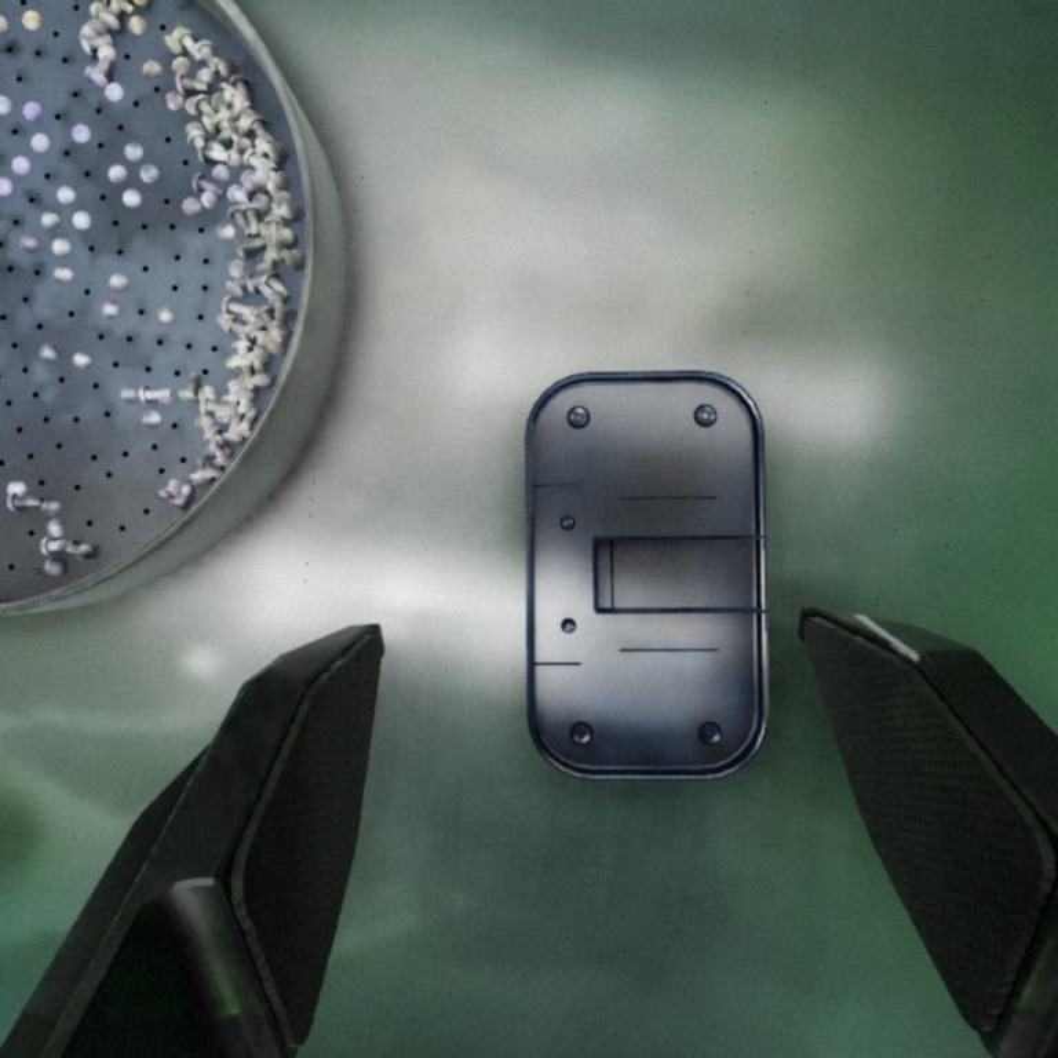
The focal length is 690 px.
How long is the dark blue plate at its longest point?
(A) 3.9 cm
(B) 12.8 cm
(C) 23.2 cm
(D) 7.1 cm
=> D
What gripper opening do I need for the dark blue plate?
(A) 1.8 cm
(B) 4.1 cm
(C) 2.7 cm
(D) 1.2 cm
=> B
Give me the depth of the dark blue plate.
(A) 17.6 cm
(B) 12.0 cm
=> B
